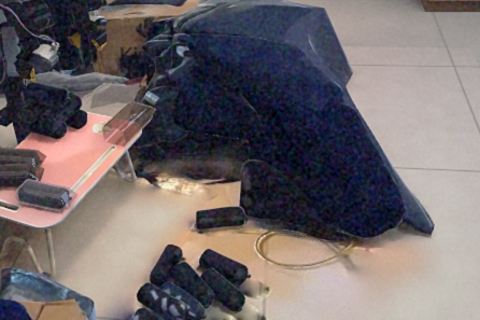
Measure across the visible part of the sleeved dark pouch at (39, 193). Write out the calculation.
Real size ≈ 17.7 cm
Opposite edges: (17, 189), (72, 201)
Apparent size = √((72 − 17)² + (201 − 189)²) = 56 px
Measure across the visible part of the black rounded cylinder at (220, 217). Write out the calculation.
Real size ≈ 16.6 cm
Opposite edges: (196, 219), (245, 215)
Apparent size = √((245 − 196)² + (219 − 215)²) = 49 px
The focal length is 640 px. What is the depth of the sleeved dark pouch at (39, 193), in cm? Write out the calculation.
Depth = focal length × real size ÷ apparent size = 640 × 17.7 ÷ 56 = 202.3 cm
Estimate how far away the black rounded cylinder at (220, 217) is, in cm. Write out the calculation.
Depth = focal length × real size ÷ apparent size = 640 × 16.6 ÷ 49 = 216.8 cm
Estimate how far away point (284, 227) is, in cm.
215.3
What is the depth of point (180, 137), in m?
2.316
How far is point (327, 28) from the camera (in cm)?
274.5
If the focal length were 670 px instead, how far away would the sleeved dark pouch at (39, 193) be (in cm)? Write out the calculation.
Depth = focal length × real size ÷ apparent size = 670 × 17.7 ÷ 56 = 211.8 cm
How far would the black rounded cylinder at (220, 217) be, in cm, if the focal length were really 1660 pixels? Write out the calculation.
Depth = focal length × real size ÷ apparent size = 1660 × 16.6 ÷ 49 = 562.4 cm
